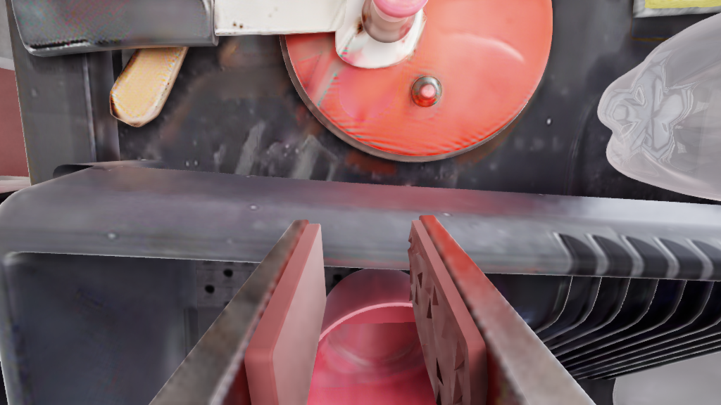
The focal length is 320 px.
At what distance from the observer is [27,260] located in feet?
0.405

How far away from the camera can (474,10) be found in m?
0.186

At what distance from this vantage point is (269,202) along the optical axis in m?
0.141

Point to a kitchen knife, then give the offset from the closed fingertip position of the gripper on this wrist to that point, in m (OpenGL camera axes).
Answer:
(151,94), offset (-0.132, 0.082, -0.121)

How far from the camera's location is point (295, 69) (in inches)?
7.76

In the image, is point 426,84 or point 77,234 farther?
point 426,84

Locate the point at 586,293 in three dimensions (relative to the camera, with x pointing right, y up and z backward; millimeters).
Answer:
(101, -41, -143)

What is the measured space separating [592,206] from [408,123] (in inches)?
4.46

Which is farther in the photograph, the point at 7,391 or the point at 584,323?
the point at 584,323

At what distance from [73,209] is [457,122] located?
199 mm

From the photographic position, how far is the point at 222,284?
0.760 ft

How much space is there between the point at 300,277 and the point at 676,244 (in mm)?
177

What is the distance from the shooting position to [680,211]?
0.181 meters

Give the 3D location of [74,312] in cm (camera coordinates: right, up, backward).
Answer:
(-13.0, -5.0, -14.5)

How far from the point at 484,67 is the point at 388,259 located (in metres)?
0.141

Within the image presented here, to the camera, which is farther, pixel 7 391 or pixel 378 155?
pixel 378 155

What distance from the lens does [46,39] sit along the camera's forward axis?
172 mm

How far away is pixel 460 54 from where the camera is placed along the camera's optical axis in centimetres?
19.1
